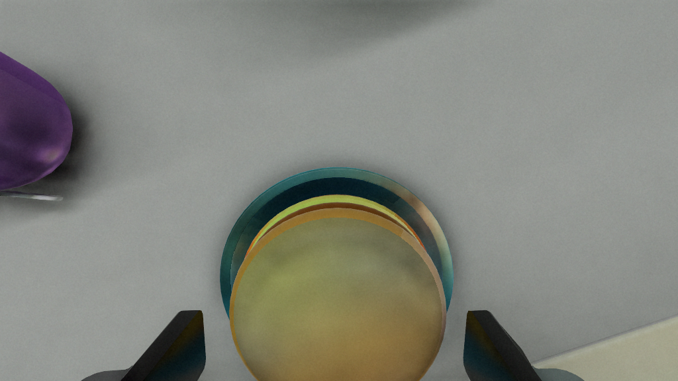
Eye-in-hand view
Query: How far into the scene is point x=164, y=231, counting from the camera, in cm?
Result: 17.0 cm
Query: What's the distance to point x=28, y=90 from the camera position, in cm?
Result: 13.7 cm
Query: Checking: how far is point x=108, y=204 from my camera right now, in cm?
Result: 17.0 cm
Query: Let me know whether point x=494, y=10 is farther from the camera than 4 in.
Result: Yes
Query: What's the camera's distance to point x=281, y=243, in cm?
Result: 10.3 cm
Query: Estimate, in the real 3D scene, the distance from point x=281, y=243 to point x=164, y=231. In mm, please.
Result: 94 mm
